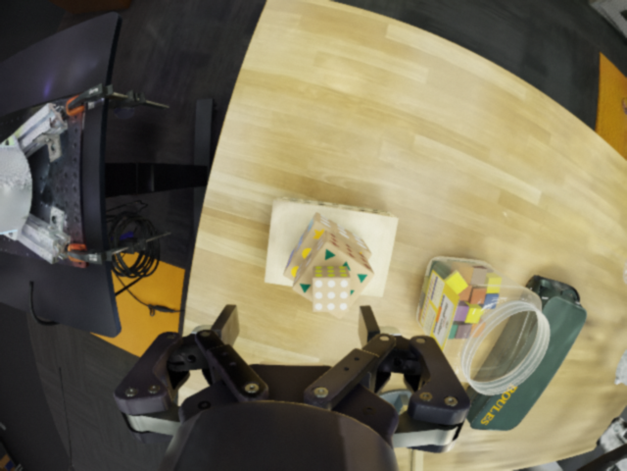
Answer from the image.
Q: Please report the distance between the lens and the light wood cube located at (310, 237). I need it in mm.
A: Close to 305 millimetres.
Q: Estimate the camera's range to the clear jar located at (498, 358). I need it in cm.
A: 34.7 centimetres.
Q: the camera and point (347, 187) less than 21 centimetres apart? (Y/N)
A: N
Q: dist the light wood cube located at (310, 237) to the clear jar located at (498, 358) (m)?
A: Just about 0.324 metres.
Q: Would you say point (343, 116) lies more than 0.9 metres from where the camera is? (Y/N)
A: N
